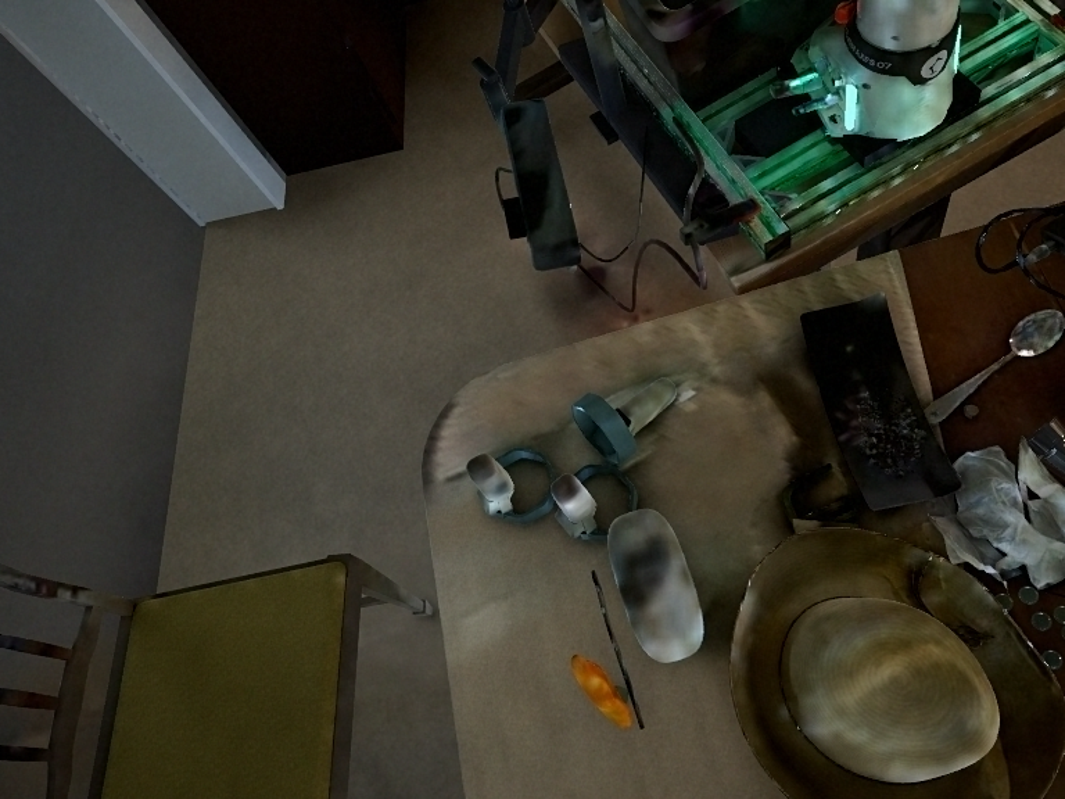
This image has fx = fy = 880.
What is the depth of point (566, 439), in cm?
113.7
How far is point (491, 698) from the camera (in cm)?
102.7
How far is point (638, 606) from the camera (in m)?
0.943
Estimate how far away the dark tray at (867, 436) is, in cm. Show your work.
Actual size ≈ 25.6 cm
Opposite edges: (835, 306), (917, 502)
Apparent size = √((917 - 835)² + (502 - 306)²) = 212 px
Distance = focal length · actual size / apparent size = 880 · 25.6 / 212 = 106.3 cm
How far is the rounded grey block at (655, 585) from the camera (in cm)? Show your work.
Actual size ≈ 16.4 cm
Opposite edges: (631, 512), (680, 660)
Apparent size = √((680 - 631)² + (660 - 512)²) = 156 px
Distance = focal length · actual size / apparent size = 880 · 16.4 / 156 = 92.5 cm
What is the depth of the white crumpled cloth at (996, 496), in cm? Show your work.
Actual size ≈ 14.5 cm
Opposite edges: (996, 445), (996, 578)
Apparent size = 578 - 445 = 133 px
Distance = focal length · actual size / apparent size = 880 · 14.5 / 133 = 95.9 cm
